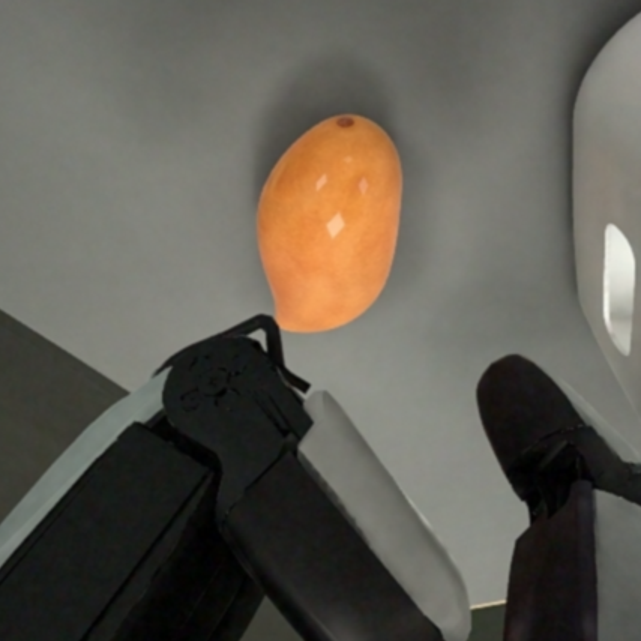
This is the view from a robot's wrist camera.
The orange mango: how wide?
Approximately 61 millimeters

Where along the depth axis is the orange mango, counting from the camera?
Approximately 182 millimeters

